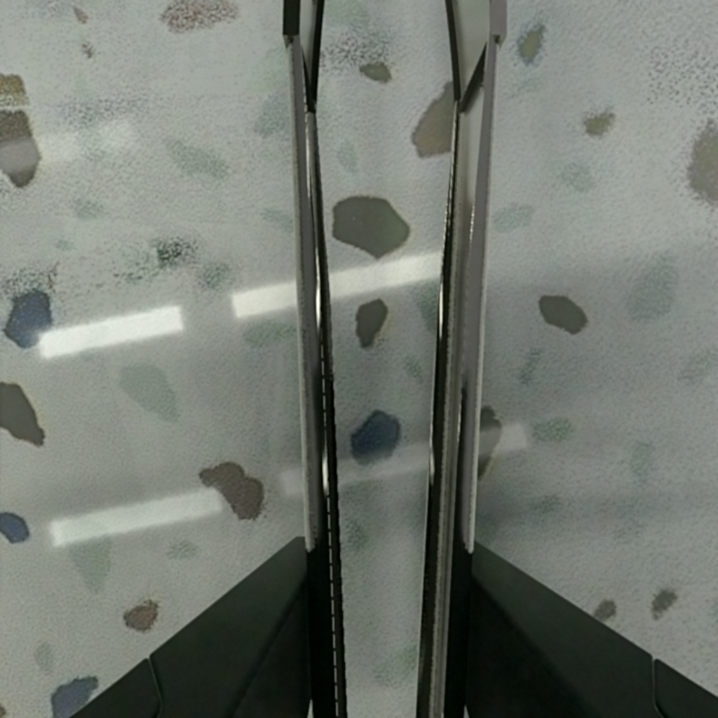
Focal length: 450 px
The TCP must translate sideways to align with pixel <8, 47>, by 9.4 cm left.
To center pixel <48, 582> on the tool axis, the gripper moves 8.5 cm left and 3.1 cm down.
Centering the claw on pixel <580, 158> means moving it 5.7 cm right and 8.1 cm up.
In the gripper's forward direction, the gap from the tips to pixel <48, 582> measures 4.2 cm.
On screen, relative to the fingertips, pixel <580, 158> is higher.
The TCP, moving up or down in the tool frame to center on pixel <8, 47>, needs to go 11.0 cm up.
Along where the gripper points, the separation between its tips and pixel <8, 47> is 5.9 cm.
